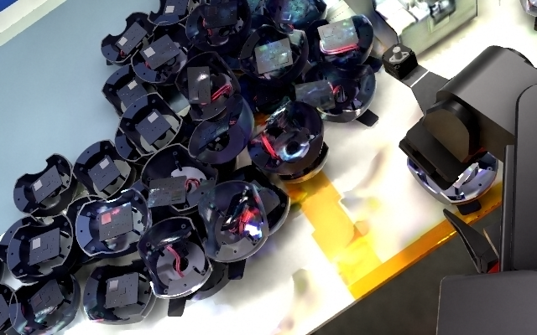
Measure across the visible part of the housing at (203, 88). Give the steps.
Real size ≈ 7.9 cm
Opposite edges: (185, 98), (233, 74)
Size in the image = √((233 - 185)² + (98 - 74)²) = 54 px
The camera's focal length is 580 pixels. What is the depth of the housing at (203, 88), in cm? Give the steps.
Depth = focal length · real size / size in the image = 580 · 7.9 / 54 = 84.9 cm
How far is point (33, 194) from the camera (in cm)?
91.5
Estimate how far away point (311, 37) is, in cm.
85.6
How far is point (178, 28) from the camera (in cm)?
89.3
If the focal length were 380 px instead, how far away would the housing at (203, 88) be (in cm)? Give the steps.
Depth = focal length · real size / size in the image = 380 · 7.9 / 54 = 55.6 cm
